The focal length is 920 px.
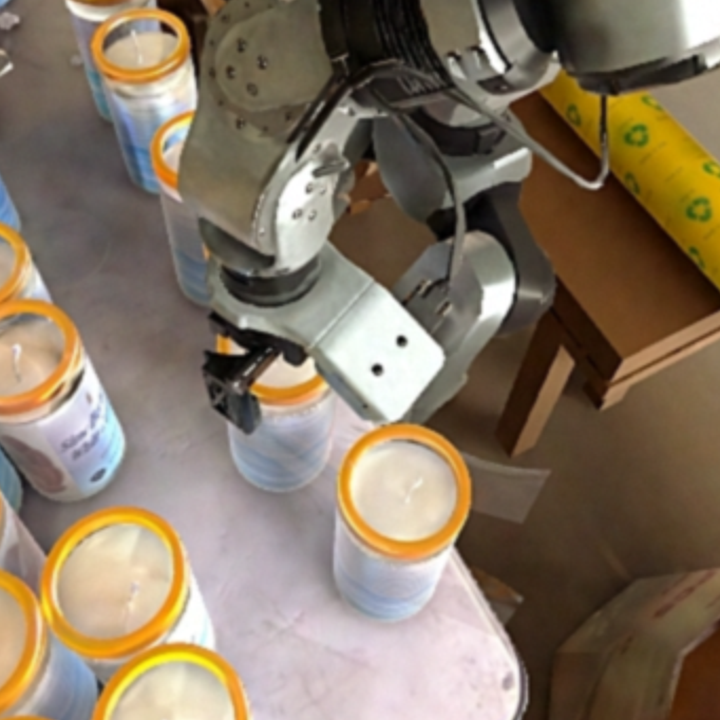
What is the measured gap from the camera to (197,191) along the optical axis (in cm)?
37.1

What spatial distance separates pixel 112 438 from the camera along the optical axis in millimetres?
605

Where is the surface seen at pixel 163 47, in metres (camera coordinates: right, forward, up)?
(-0.146, 0.661, 0.234)

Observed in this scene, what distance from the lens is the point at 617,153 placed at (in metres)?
1.073

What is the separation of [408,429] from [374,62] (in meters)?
0.236

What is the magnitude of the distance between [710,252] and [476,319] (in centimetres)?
38.4

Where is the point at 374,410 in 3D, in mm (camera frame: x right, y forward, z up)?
(7, 427, -21)

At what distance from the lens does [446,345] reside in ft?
2.599

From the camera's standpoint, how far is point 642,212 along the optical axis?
3.641 feet

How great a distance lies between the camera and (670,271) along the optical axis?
3.509 ft

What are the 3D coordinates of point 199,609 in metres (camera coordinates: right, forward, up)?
(-0.084, 0.508, -0.128)

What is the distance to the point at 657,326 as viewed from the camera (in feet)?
3.390

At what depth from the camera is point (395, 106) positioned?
32.8cm

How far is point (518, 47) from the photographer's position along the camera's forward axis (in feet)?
0.945
